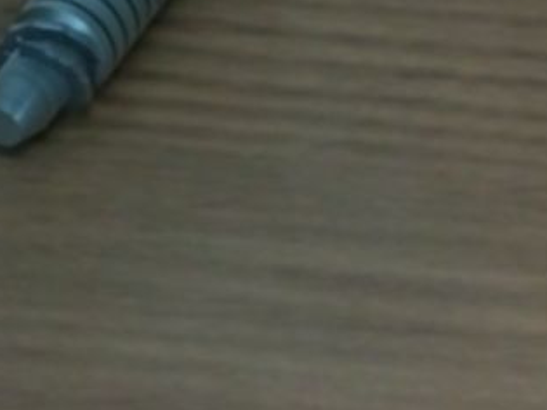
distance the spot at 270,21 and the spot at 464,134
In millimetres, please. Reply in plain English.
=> The spot at 464,134 lies at a distance from the spot at 270,21 of about 26 millimetres.
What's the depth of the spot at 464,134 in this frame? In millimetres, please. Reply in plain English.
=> From the viewpoint of this photo, the spot at 464,134 is 479 millimetres away.
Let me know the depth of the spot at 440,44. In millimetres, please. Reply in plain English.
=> The depth of the spot at 440,44 is 489 millimetres.
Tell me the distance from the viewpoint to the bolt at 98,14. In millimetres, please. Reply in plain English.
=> The camera sees the bolt at 98,14 at a depth of 477 millimetres.
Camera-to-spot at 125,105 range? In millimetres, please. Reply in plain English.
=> The camera is separated from the spot at 125,105 by 482 millimetres.
